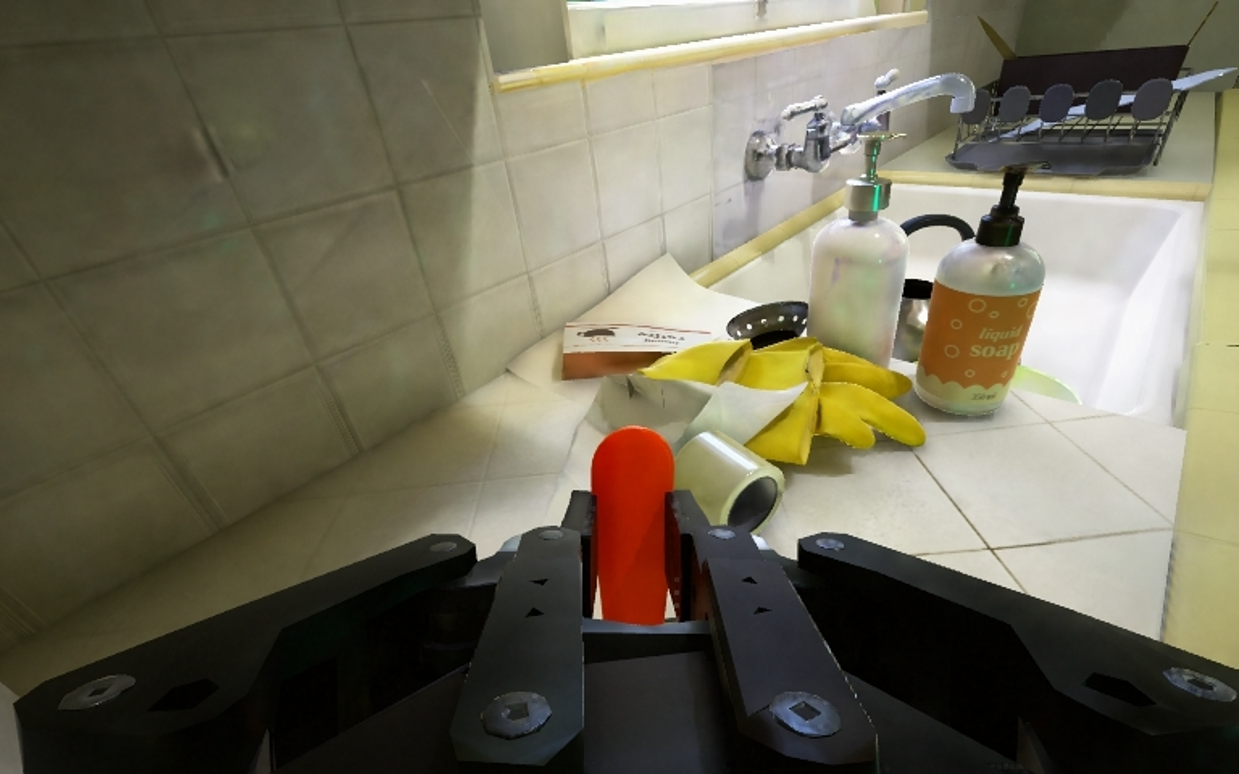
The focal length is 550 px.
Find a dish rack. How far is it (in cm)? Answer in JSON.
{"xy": [1138, 147], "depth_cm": 105.5}
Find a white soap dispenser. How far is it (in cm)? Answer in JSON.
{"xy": [842, 278], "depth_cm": 43.4}
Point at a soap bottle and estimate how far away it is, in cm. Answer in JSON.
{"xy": [963, 347], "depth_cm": 40.4}
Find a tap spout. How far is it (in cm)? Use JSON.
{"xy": [917, 91], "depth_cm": 71.1}
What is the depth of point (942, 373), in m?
0.424
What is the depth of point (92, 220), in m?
0.312
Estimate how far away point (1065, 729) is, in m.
0.057
